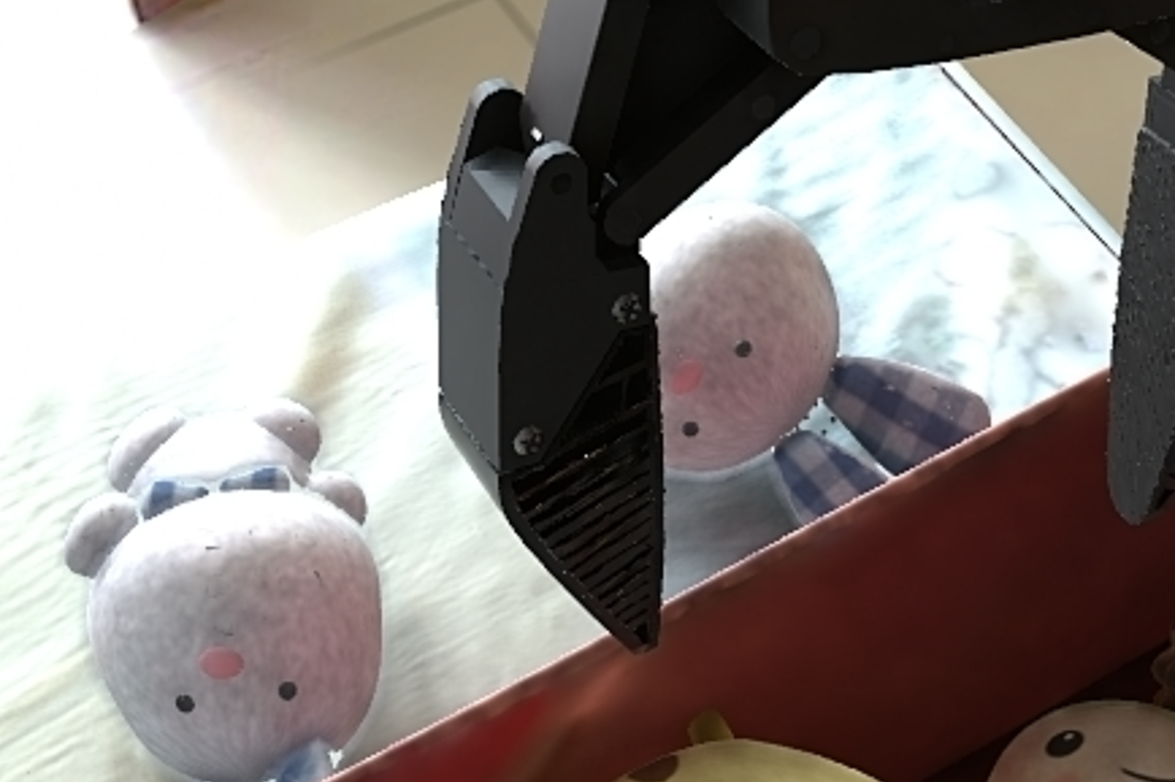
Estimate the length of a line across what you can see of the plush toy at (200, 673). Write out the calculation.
Actual span: about 7.8 cm
Endpoints: (95, 692), (392, 639)
Span in pixels = sqrt((392 - 95)^2 + (692 - 639)^2) = 302 px
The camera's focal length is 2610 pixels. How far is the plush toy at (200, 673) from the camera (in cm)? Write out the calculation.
Distance = focal length * actual span / span in pixels = 2610 * 7.8 / 302 = 67.4 cm
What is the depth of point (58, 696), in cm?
72.0
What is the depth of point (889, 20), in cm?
35.5
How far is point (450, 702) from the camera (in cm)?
71.1
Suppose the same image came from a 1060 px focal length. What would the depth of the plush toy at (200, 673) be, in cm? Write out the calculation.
Distance = focal length * actual span / span in pixels = 1060 * 7.8 / 302 = 27.4 cm
